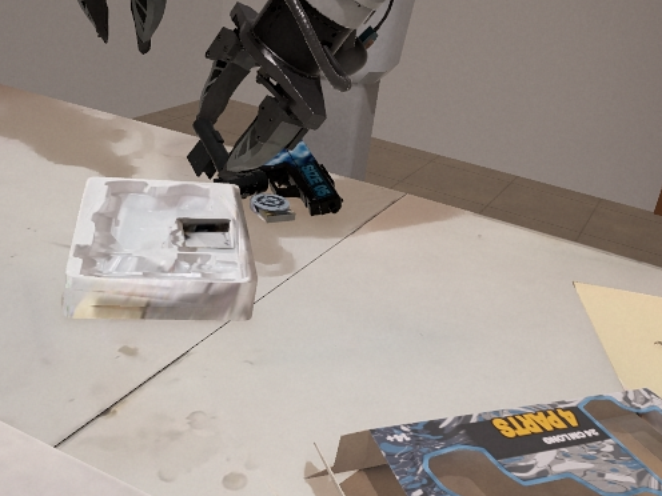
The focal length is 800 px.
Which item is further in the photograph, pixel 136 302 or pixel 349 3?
pixel 136 302

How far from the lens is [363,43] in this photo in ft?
2.285

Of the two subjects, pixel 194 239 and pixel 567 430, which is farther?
pixel 194 239

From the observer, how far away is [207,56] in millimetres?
703

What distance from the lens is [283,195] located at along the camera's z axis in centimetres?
92.5

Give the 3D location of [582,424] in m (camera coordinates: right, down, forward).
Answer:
(0.174, 0.122, 0.550)

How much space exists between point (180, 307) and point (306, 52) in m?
0.230

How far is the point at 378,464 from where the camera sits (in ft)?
1.724

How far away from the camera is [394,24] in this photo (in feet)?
3.401

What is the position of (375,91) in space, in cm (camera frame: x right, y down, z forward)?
(6.4, -22.5, 114.6)

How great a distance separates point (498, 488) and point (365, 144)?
716 mm

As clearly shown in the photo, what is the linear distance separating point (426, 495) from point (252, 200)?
49.8 centimetres

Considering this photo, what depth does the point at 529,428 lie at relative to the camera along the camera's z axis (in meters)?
0.536

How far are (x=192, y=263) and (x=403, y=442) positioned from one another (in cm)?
28.6

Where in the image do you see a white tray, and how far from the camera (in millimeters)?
(114,247), 716 millimeters

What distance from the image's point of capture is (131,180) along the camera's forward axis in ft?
2.758

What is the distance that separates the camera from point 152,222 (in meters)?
0.808
